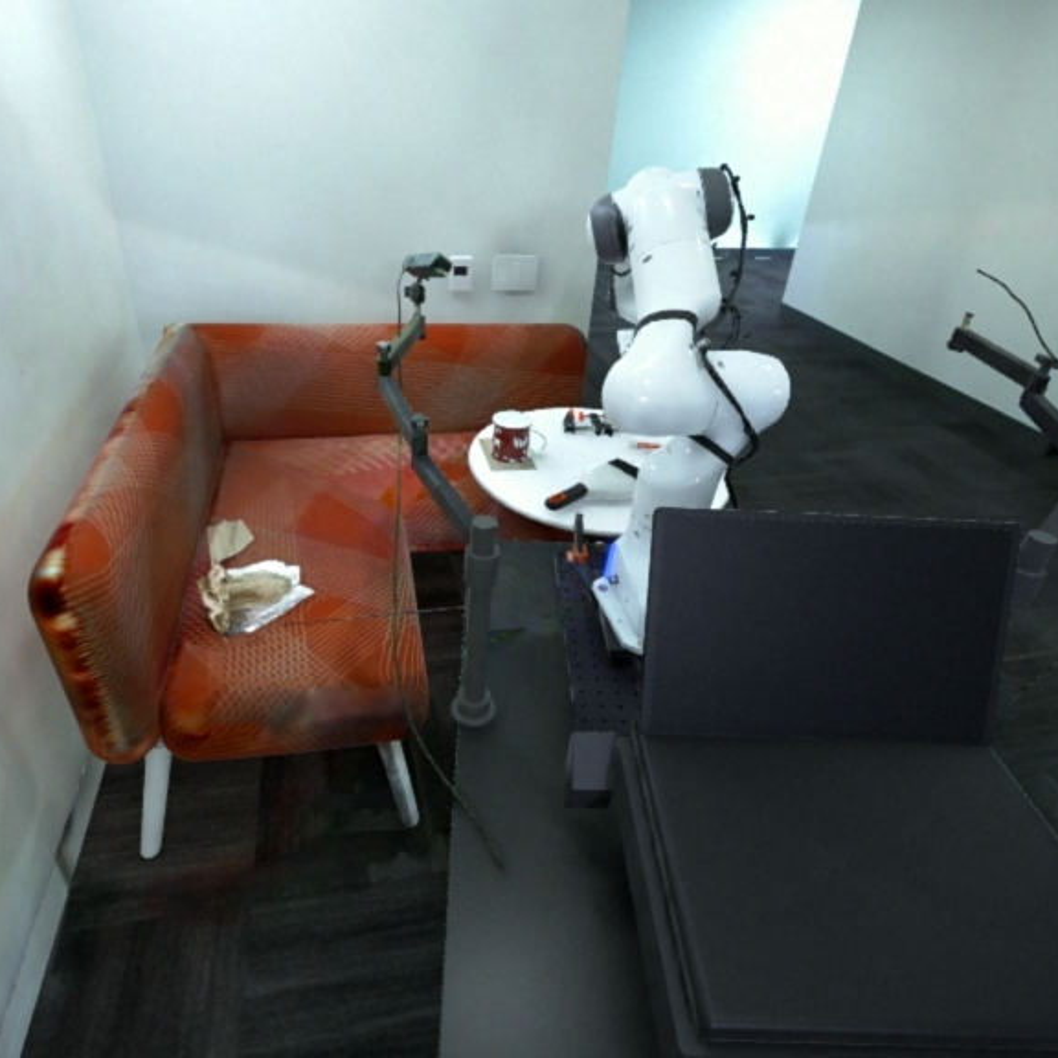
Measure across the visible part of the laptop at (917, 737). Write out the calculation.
Physical span ≈ 44.8 cm
Endpoints: (909, 1044), (923, 518)
Span in pixels = √((923 - 909)² + (1044 - 518)²) = 526 px
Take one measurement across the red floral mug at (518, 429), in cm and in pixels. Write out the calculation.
Physical span ≈ 12.3 cm
Endpoints: (518, 411), (518, 464)
Span in pixels = 464 - 411 = 53 px
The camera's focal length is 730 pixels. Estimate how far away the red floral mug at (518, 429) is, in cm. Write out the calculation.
Distance = focal length × physical span / span in pixels = 730 × 12.3 / 53 = 169.4 cm
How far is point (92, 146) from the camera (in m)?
2.033
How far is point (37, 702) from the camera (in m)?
1.439
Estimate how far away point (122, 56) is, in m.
2.003
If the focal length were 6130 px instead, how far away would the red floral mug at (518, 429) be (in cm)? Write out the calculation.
Distance = focal length × physical span / span in pixels = 6130 × 12.3 / 53 = 1422.6 cm
